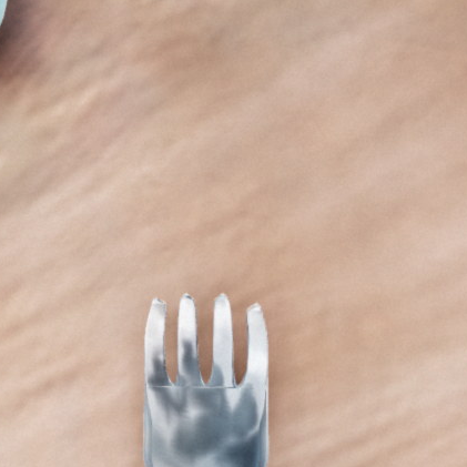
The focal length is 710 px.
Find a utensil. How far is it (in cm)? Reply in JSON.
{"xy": [210, 427], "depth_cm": 14.4}
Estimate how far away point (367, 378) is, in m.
0.167
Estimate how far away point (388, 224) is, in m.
0.171
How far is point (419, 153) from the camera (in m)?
0.172
